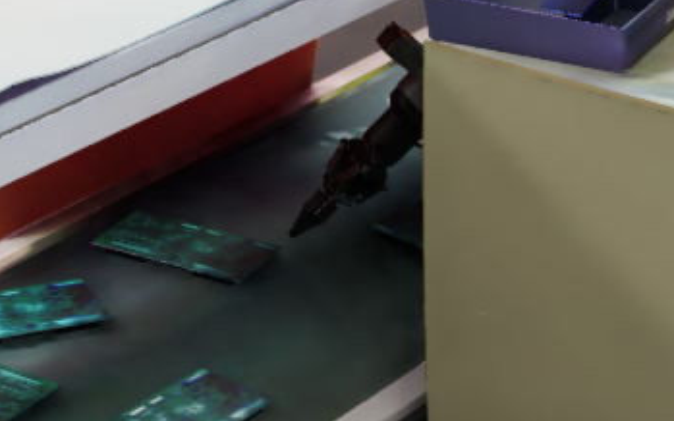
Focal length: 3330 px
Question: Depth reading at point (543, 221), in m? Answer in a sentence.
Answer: The depth is 3.10 m.

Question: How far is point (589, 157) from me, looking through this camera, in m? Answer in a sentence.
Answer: That's 3.04 m.

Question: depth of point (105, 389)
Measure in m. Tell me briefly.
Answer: Roughly 3.39 m.

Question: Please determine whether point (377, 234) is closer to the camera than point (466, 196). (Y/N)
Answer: N.

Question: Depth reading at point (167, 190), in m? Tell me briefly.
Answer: Depth: 3.82 m.

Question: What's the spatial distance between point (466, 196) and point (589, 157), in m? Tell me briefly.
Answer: Roughly 0.15 m in a straight line.

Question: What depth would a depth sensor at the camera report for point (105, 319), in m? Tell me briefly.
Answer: Around 3.50 m.

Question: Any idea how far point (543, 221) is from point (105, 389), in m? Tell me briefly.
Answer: 0.54 m or so.

